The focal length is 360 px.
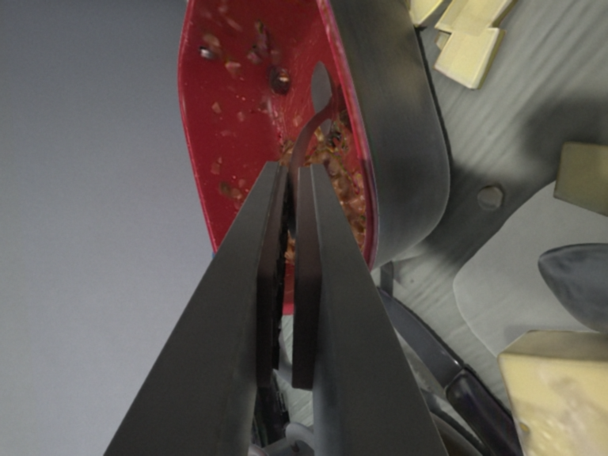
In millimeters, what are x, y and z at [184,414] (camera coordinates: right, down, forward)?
(-8, 13, 24)

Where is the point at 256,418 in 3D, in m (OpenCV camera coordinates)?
(-0.067, 0.270, 0.505)

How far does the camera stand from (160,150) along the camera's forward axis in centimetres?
154.9

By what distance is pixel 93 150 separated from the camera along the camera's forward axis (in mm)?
1437

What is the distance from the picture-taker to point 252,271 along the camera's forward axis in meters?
0.041

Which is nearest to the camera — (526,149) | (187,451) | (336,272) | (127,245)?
(187,451)

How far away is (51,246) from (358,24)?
1284mm

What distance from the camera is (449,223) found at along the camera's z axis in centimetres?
23.0

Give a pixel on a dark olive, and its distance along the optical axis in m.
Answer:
(283, 79), 0.341 m

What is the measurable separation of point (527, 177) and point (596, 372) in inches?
3.69

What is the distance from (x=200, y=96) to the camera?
355 mm

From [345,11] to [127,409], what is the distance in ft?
3.479

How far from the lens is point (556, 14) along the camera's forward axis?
161 millimetres

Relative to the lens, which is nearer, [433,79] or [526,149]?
[526,149]

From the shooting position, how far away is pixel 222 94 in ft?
1.184

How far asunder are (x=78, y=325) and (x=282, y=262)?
118.5 centimetres

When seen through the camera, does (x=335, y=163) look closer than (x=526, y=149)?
No

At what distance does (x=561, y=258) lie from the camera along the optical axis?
0.165 m
